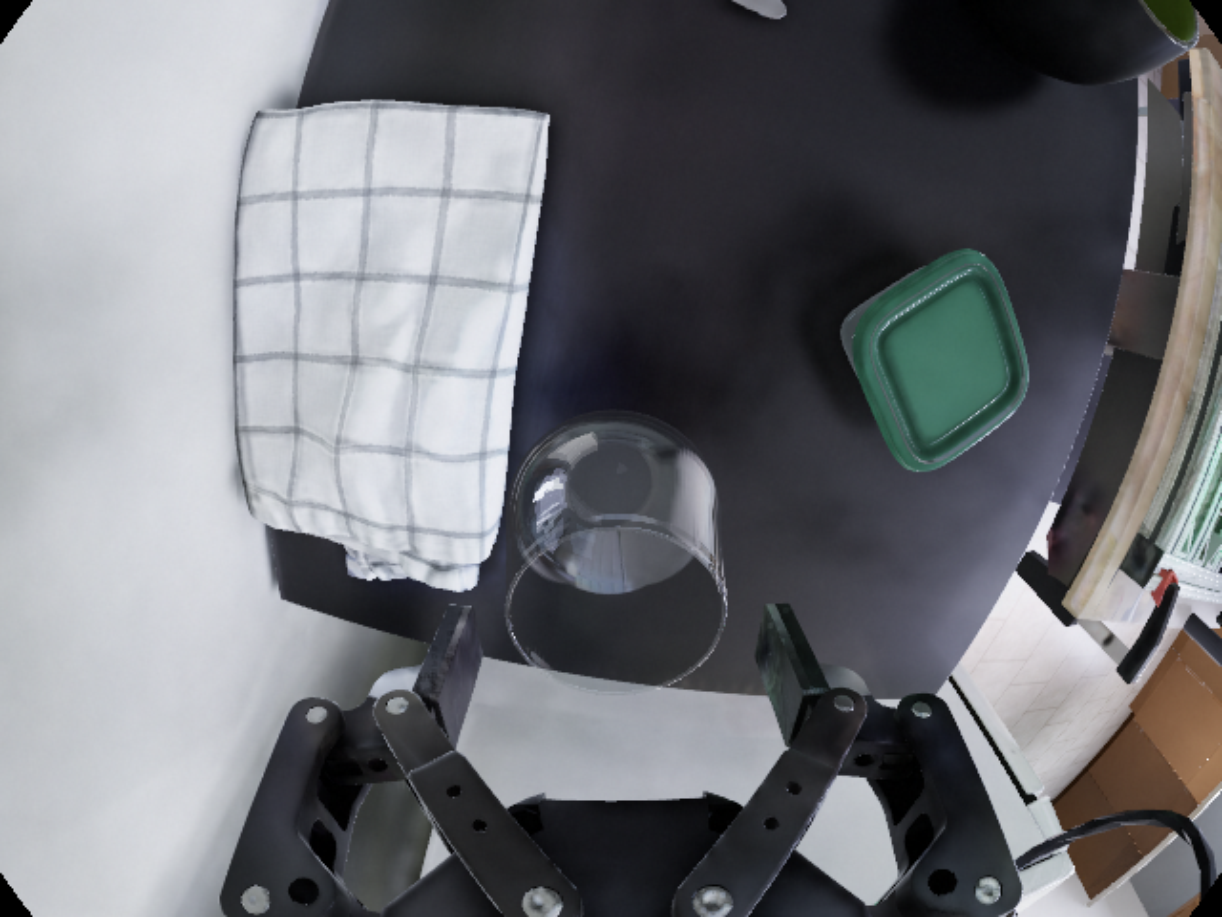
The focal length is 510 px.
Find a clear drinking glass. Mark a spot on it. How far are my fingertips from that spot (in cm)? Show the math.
Where the fingertips would meet: at (618, 607), depth: about 15.5 cm
Clear drinking glass: at (648, 514), depth: about 14.4 cm
Forward = object depth - fingertip depth = 14.4 - 15.5 = -1.1 cm
Right of the fingertips: about 0.8 cm
Down from the fingertips: about -3.1 cm
Total distance = sqrt(forward^2 + right^2 + down^2) = sqrt((-1.1)^2 + 0.8^2 + (-3.1)^2) = 3.4 cm
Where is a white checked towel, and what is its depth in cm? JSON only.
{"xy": [354, 298], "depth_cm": 20.2}
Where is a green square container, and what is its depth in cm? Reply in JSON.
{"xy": [938, 363], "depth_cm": 19.2}
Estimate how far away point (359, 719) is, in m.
0.097
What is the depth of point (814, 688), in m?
0.105
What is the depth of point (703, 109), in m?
0.186
